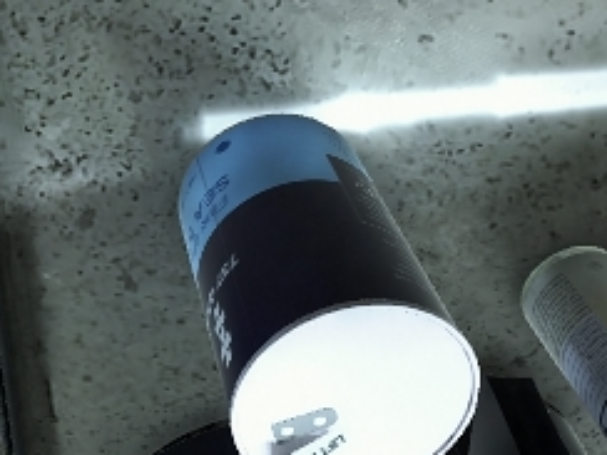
the blue salt canister at 307,254 observed depth: 360 millimetres
the spot at pixel 205,409 observed depth: 528 millimetres
the spot at pixel 518,272 observed depth: 526 millimetres
the spot at pixel 386,43 observed depth: 441 millimetres
the spot at pixel 41,321 observed depth: 476 millimetres
the spot at pixel 369,53 observed depth: 441 millimetres
